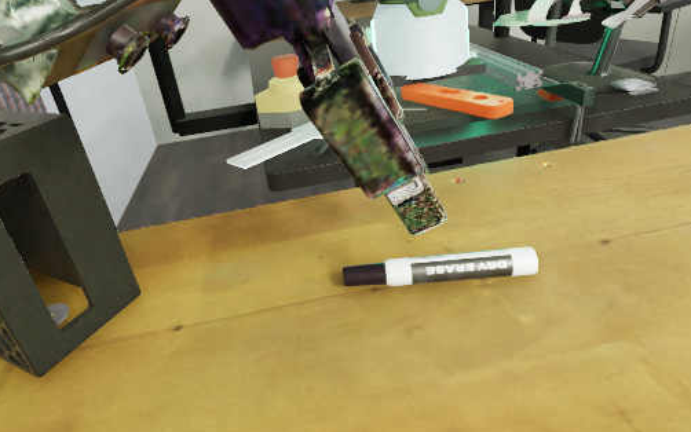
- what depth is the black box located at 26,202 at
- approximately 305 mm
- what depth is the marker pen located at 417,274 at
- approximately 294 mm
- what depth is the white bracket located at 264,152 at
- approximately 604 mm
